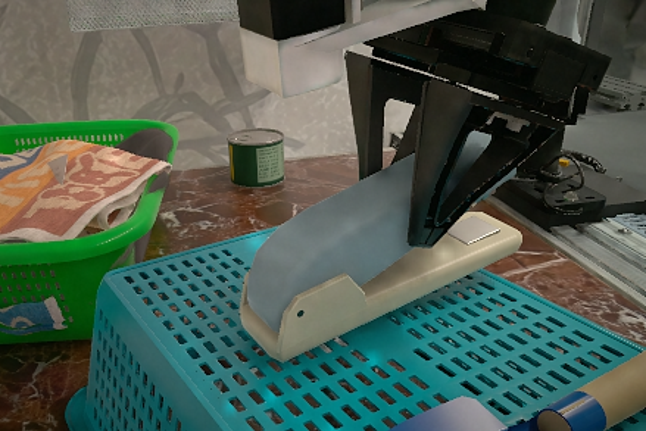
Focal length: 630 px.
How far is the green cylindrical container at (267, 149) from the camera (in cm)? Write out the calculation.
Real size ≈ 7.0 cm
Opposite edges: (229, 159), (283, 157)
Apparent size = √((283 − 229)² + (159 − 157)²) = 54 px
Depth = focal length × real size / apparent size = 630 × 7.0 / 54 = 81.7 cm
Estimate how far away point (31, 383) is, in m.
0.465
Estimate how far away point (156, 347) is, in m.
0.308
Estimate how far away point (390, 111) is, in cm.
101.2
